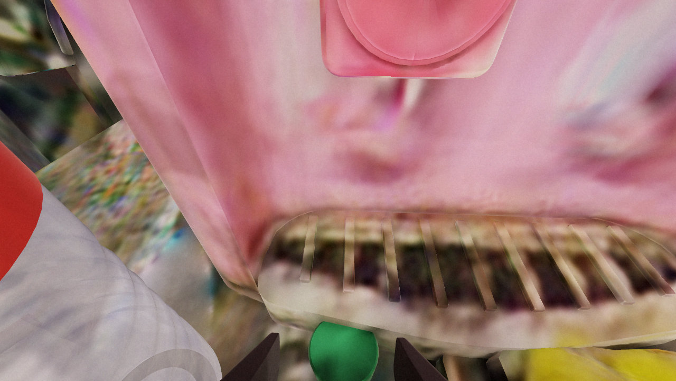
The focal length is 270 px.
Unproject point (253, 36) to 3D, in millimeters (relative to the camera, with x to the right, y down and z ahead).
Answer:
(-27, -49, 88)

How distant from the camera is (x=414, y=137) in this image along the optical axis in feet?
0.416

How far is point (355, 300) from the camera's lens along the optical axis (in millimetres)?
122

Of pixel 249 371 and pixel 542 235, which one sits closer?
pixel 249 371

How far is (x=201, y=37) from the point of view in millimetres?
72

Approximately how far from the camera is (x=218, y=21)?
0.254ft

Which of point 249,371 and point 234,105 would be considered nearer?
point 249,371

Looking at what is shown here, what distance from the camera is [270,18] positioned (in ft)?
0.287

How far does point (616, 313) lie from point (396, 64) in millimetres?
146

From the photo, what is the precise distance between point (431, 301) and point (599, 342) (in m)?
0.066

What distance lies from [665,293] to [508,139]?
0.096 metres

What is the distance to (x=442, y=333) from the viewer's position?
0.113 metres

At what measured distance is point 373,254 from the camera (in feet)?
0.455

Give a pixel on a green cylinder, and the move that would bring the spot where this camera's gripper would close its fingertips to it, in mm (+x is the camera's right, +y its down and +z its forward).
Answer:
[338,350], offset (0, 9, 15)

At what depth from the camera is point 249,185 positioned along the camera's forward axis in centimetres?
11.0

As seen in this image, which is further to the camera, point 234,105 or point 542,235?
point 542,235

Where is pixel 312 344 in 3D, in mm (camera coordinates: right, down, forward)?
(-11, 65, 116)

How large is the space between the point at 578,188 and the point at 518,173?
0.035 metres
